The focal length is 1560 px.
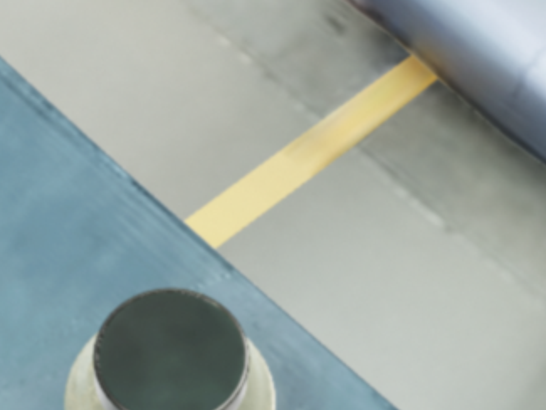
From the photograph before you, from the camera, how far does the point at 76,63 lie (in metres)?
1.79

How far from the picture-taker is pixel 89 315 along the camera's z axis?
768 millimetres

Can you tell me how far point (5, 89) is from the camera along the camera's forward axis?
83.7cm

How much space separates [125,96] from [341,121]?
24.4cm

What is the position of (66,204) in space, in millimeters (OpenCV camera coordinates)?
(-106, 0, 802)

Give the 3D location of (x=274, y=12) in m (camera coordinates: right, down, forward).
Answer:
(0.002, -0.224, 1.846)

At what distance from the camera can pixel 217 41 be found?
5.961ft

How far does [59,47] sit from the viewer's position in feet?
5.89

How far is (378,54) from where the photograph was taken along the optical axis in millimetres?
1823

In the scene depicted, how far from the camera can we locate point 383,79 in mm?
1804

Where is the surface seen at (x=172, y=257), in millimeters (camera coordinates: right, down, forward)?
(-51, 27, 789)

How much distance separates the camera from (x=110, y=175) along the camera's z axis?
81.3 cm

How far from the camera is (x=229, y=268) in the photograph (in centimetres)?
78.8
